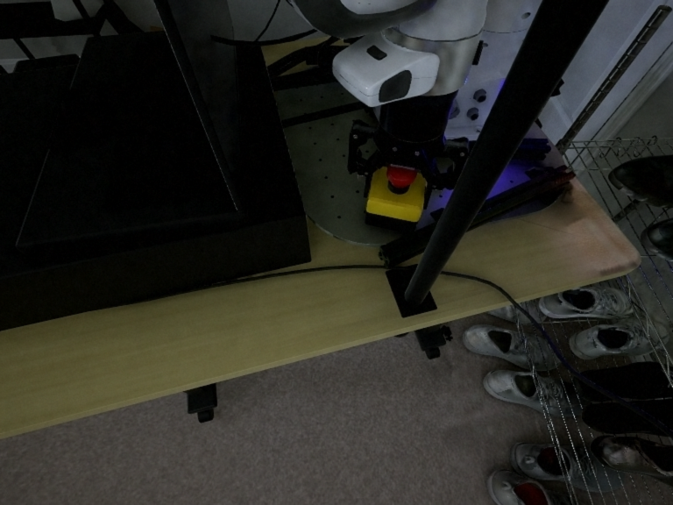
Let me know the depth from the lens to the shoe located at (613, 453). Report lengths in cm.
82.9 centimetres
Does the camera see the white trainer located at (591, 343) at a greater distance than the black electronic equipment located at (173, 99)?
yes
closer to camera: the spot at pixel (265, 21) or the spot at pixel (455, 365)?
the spot at pixel (455, 365)
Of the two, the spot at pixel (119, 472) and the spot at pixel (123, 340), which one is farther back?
the spot at pixel (119, 472)
